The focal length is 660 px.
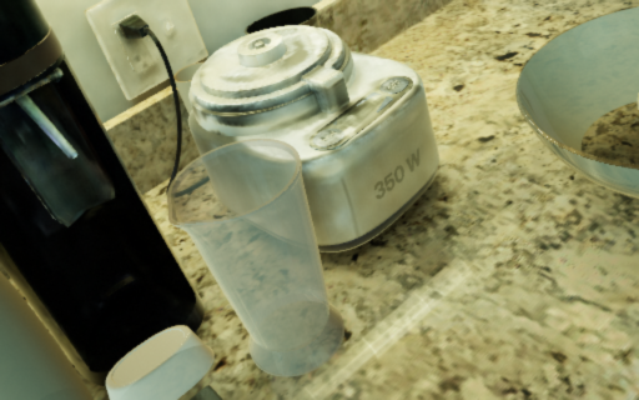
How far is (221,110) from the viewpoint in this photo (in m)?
0.648

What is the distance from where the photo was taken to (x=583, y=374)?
498mm

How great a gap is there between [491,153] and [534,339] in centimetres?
26.7

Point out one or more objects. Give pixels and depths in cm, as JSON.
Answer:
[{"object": "power plug", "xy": [140, 29], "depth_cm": 75.6}, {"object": "small white container", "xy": [161, 359], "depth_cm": 56.3}, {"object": "clear plastic pitcher", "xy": [276, 304], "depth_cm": 51.4}]

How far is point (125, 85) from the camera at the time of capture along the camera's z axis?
0.804m

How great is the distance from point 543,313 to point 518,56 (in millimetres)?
457

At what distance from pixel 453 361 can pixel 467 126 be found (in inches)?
13.63

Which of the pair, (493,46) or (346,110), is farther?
(493,46)

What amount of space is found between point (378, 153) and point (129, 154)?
0.359 metres

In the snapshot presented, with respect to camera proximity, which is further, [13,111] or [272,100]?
[272,100]

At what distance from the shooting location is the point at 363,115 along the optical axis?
2.042 ft

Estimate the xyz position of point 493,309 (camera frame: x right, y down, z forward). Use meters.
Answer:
(0.149, 0.094, 0.568)

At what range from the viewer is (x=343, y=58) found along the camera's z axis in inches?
26.65

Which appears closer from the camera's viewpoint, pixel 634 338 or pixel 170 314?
pixel 634 338

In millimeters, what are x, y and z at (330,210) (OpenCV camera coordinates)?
(10, 10, 617)

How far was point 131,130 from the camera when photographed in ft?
2.676

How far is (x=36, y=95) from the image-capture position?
20.81 inches

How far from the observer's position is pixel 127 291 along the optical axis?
66.6 cm
